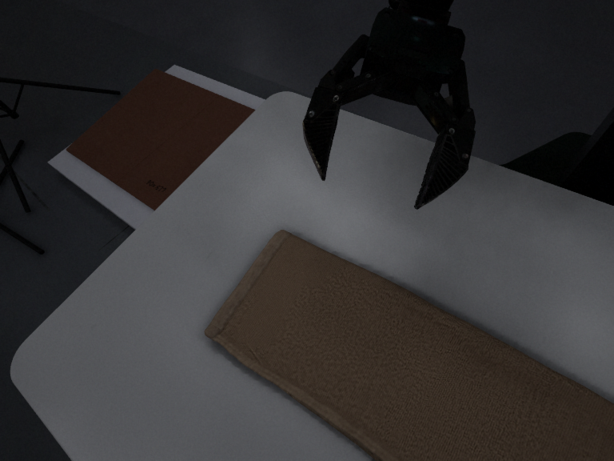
* **the box at 113,198 z distance from camera:** 150 centimetres
* **the point at 528,339 → the box at 113,198 length:** 161 centimetres
* **depth reading for the point at 573,279:** 39 centimetres
* **the point at 528,339 depth:** 36 centimetres
